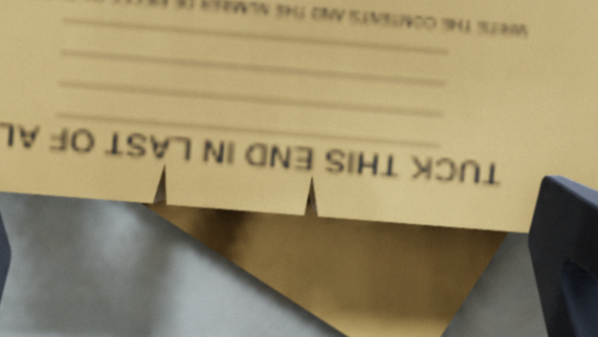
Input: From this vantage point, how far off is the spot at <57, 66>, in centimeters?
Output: 15
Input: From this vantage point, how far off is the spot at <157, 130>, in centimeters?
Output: 15
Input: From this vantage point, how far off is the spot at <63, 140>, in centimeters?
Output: 15
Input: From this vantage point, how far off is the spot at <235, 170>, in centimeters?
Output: 15
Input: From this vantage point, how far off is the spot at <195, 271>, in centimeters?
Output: 21
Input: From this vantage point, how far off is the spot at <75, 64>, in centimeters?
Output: 15
